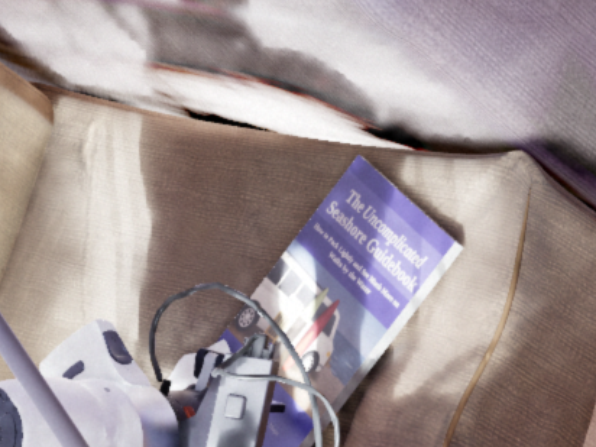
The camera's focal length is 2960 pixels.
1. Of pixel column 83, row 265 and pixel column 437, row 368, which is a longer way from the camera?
Pixel column 83, row 265
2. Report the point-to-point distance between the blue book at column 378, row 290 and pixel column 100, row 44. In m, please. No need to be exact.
0.4 meters
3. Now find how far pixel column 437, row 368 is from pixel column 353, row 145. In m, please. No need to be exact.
0.3 meters
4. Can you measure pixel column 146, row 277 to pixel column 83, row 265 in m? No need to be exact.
0.1 meters
